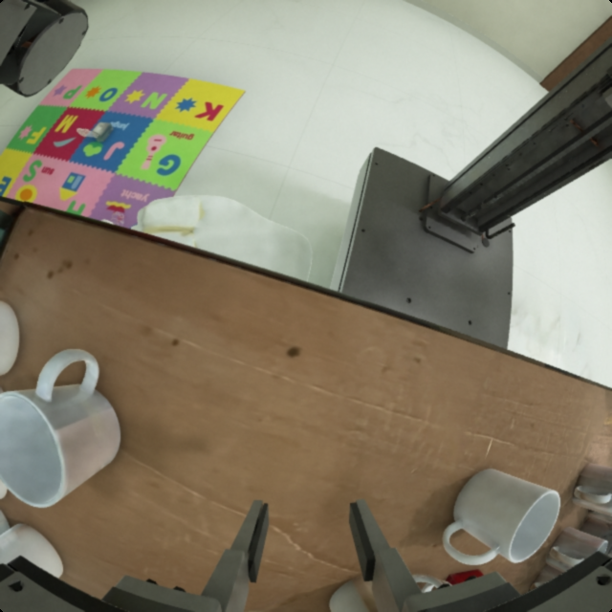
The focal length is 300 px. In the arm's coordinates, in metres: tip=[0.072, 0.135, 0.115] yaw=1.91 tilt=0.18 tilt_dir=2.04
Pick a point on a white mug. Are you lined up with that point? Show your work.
White mug: at (489, 517)
Going straight down, the gripper lands at: (282, 441)
Offset right in the image ≈ 0.194 m
Offset up in the image ≈ -0.095 m
Image right, in the arm's axes = (cos(yaw), sin(yaw)) = (cos(1.91), sin(1.91)) = (-0.333, 0.943)
Image up, in the arm's axes = (-sin(yaw), cos(yaw)) = (-0.943, -0.333)
Move = offset right × image right + offset up × image up = 0.194 × (-0.333, 0.943) + (-0.095) × (-0.943, -0.333) = (0.025, 0.215) m
New position = tip + move = (0.072, 0.135) + (0.025, 0.215) = (0.097, 0.350) m
Length of the move = √(0.025² + 0.215²) = 0.216 m
Lined up (within 0.02 m)? 0.216 ≥ 0.02, so no
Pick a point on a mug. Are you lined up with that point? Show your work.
Mug: at (68, 437)
Going straight down, the gripper lands at: (282, 441)
Offset right in the image ≈ -0.149 m
Offset up in the image ≈ 0.017 m
Image right, in the arm's axes = (cos(yaw), sin(yaw)) = (cos(1.91), sin(1.91)) = (-0.333, 0.943)
Image up, in the arm's axes = (-sin(yaw), cos(yaw)) = (-0.943, -0.333)
Move = offset right × image right + offset up × image up = -0.149 × (-0.333, 0.943) + 0.017 × (-0.943, -0.333) = (0.034, -0.146) m
New position = tip + move = (0.072, 0.135) + (0.034, -0.146) = (0.106, -0.011) m
Length of the move = √(0.034² + (-0.146)²) = 0.150 m
Lined up (within 0.02 m)? 0.150 ≥ 0.02, so no
